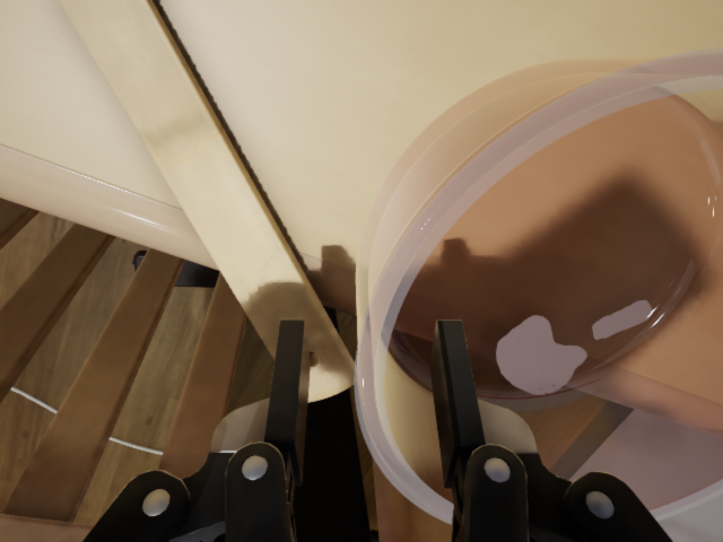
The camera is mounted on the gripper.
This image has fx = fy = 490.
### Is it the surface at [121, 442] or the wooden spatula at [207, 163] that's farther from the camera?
The surface at [121, 442]

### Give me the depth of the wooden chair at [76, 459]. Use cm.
Around 19.1 centimetres

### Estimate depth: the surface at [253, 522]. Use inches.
Around 3.6 inches

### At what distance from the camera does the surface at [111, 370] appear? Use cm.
Around 22.8 centimetres

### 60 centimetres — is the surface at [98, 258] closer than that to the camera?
Yep

